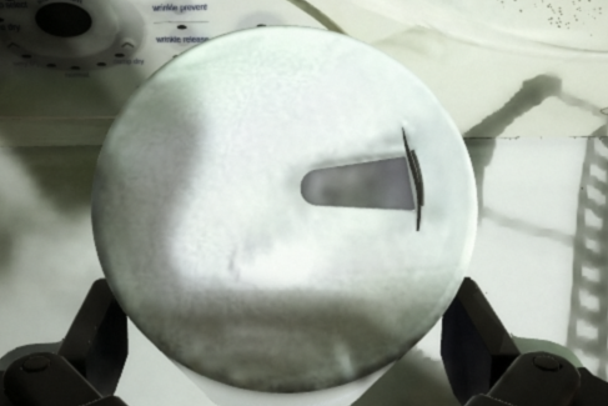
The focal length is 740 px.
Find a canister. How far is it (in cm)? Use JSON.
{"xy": [235, 191], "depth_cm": 16.2}
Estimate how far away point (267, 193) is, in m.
0.162
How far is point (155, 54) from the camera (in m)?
0.461
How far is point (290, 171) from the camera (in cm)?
16.3
